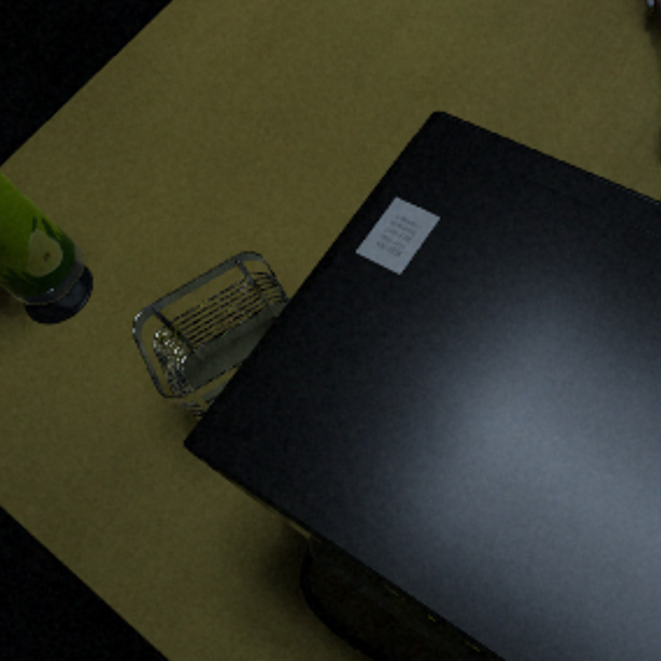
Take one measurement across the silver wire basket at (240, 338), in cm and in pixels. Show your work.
Physical size ≈ 10.9 cm
Opposite edges: (154, 386), (256, 253)
Size in the image = sqrt((256 - 154)^2 + (386 - 253)^2) = 168 px
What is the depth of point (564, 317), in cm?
40.9
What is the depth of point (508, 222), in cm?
44.1
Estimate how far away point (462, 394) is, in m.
0.40
